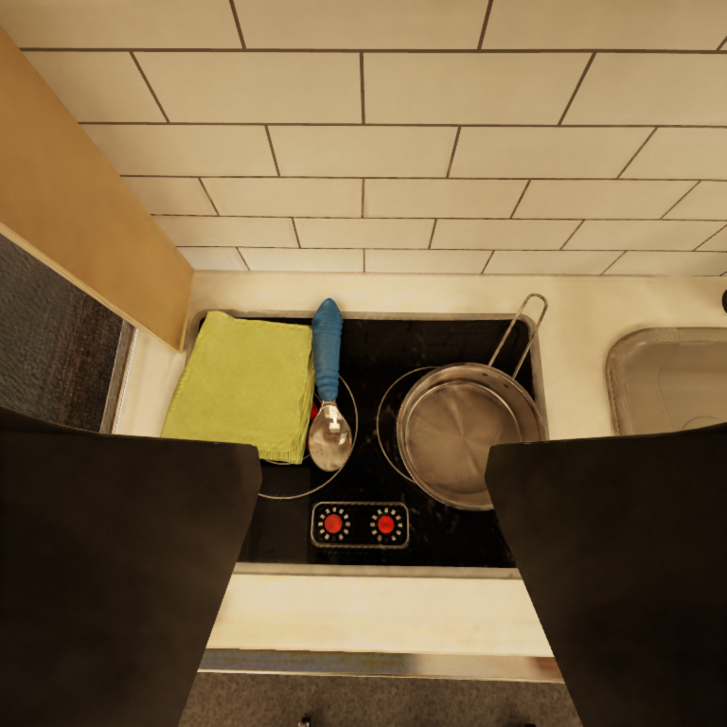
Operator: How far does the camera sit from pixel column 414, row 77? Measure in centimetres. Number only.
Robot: 18.4
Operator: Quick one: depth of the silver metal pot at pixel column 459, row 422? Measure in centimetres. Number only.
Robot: 30.4
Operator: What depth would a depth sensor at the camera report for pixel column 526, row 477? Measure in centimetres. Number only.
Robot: 8.3
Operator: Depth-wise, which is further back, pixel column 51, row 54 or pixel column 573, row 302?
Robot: pixel column 573, row 302
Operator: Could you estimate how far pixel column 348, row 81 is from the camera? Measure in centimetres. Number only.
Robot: 18.6
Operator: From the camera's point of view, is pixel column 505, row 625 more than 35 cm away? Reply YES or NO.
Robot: NO
